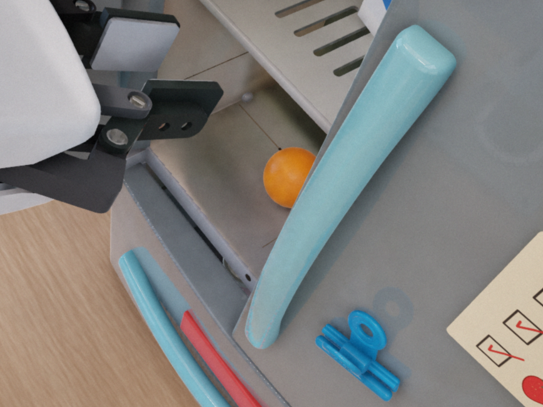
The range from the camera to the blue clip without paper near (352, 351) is 0.32 meters.
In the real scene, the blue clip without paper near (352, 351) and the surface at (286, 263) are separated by 0.07 meters, point to point.
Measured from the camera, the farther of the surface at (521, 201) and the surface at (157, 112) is the surface at (157, 112).
